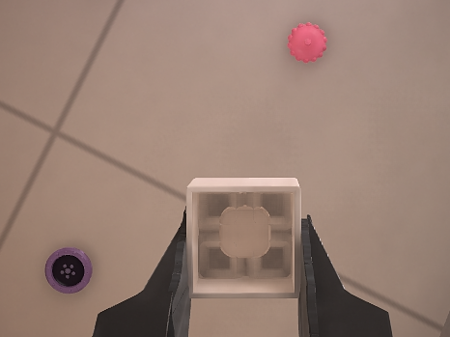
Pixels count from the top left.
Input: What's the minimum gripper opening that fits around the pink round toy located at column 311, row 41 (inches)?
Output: 1.0 inches
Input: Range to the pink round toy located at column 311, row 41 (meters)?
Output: 0.485 meters
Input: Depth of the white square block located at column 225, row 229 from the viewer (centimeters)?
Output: 14.4 centimeters
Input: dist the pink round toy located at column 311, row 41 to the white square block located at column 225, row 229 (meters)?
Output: 0.354 meters
